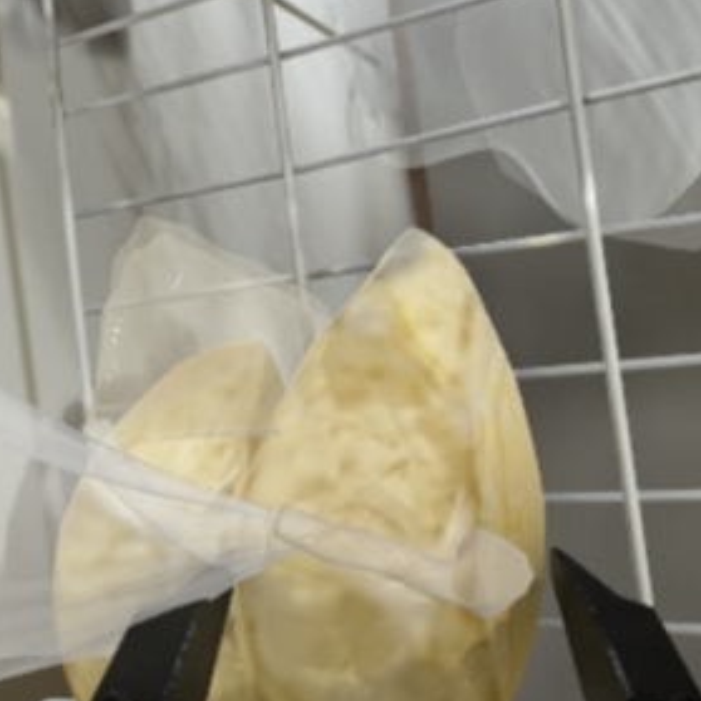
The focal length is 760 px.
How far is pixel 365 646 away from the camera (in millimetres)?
165

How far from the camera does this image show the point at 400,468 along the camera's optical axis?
165 millimetres

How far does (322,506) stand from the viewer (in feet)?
0.555

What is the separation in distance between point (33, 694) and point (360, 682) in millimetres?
154

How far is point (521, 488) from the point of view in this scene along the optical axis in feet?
0.566

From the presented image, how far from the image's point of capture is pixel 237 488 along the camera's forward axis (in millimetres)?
193

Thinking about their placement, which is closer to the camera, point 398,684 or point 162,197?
point 398,684

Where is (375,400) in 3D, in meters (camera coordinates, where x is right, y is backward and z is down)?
(0.006, -0.171, 0.011)

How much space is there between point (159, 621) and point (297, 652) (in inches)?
1.41

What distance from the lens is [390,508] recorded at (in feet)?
0.539

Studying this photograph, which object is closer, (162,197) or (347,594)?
(347,594)

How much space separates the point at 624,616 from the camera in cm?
14.9

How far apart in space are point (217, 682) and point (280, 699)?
1.6 centimetres

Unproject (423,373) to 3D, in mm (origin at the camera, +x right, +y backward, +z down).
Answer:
(17, -172, 5)

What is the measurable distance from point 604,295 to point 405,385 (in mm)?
60

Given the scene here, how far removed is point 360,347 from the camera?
0.179m
